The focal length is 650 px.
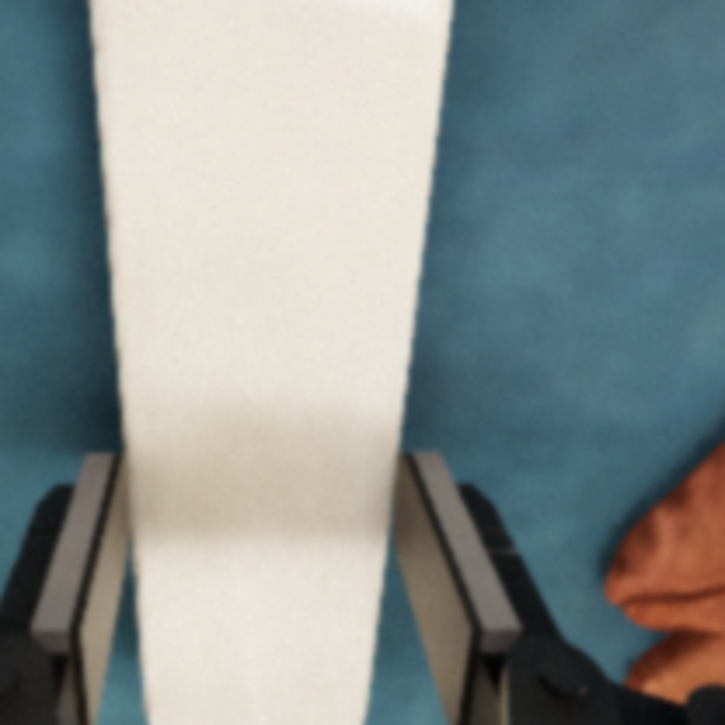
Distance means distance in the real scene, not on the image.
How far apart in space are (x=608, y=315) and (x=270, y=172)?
0.272 feet

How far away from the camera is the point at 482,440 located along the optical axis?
161mm

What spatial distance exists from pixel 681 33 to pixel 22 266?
0.12 meters

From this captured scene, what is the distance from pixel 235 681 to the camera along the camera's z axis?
15.8 centimetres

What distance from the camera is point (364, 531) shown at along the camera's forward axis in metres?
0.14

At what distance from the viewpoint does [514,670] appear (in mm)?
96

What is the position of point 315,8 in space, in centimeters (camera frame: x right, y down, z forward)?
(-0.6, -4.7, 7.8)

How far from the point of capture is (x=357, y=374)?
116 mm

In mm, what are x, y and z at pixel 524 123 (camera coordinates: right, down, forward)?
(28, -44, 117)

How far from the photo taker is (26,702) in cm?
8.1

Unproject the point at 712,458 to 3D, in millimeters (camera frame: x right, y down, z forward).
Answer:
(71, 15, 168)

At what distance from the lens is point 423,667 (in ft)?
0.67

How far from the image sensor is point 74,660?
9.3 cm

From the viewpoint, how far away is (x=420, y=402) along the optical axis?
0.15m
